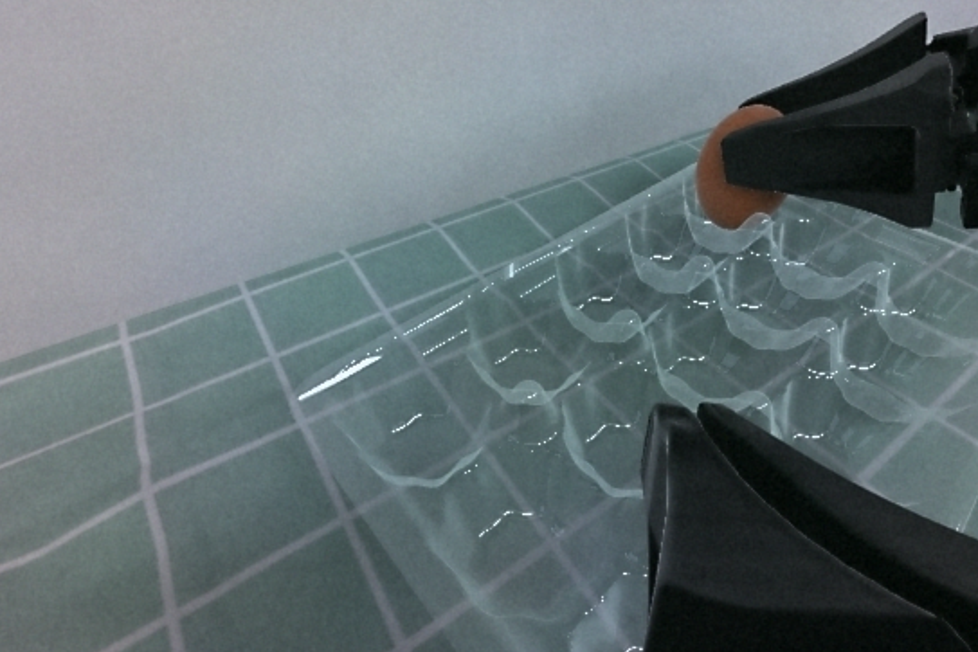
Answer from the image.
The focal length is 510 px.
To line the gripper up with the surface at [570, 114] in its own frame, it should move 1 cm to the left and 7 cm up.
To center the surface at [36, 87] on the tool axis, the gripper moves 19 cm to the left and 8 cm up.
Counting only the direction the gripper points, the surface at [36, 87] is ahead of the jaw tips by 7 cm.
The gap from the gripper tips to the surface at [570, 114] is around 22 cm.
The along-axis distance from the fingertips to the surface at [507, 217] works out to 17 cm.
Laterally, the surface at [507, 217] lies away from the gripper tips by 4 cm to the left.
